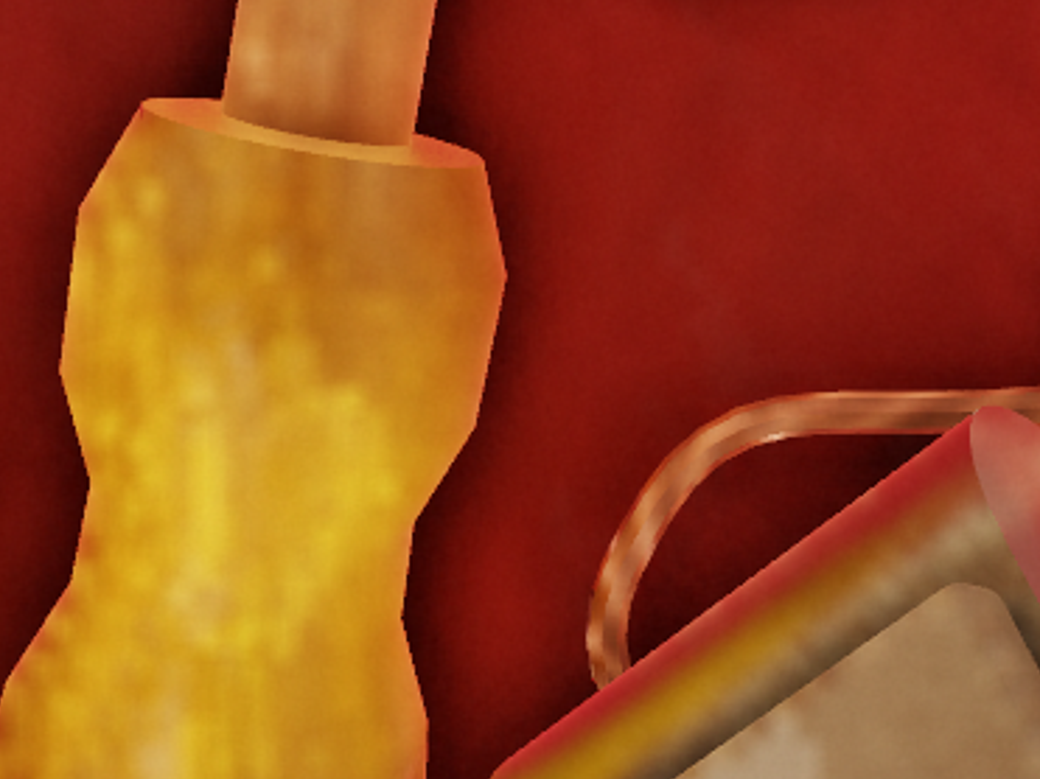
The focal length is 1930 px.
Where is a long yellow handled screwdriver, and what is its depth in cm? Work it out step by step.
Position in the image: (211, 231)
Edges: (84, 200), (504, 265)
Size in the image = √((504 - 84)² + (265 - 200)²) = 425 px
True size ≈ 1.8 cm
Distance from the camera = focal length × true size / size in the image = 1930 × 1.8 / 425 = 8.2 cm
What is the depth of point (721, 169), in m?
0.097
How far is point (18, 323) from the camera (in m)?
0.097
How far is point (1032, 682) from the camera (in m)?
0.069
